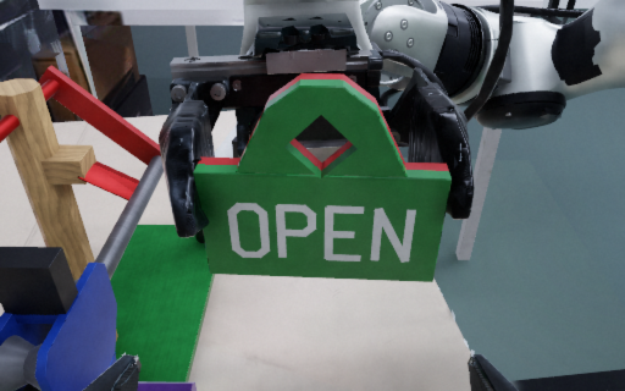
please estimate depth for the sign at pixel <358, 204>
Roughly 13.1 cm
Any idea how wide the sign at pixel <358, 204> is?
Roughly 6.6 cm
